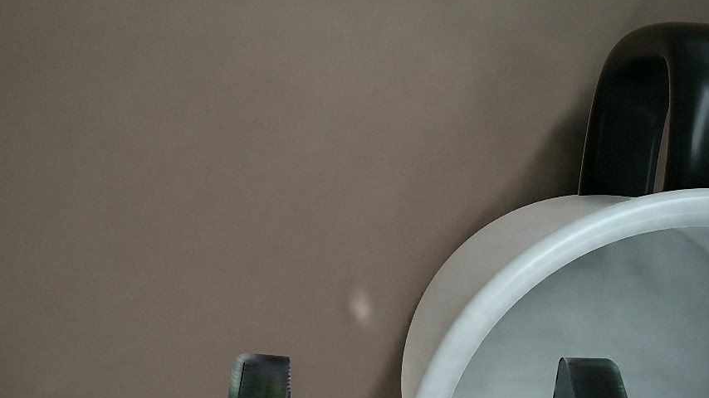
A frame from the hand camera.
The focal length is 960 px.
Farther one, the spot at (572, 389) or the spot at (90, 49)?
the spot at (90, 49)
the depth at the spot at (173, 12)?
Around 23.0 centimeters.
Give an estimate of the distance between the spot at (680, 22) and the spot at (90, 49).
Just about 13.6 centimeters.
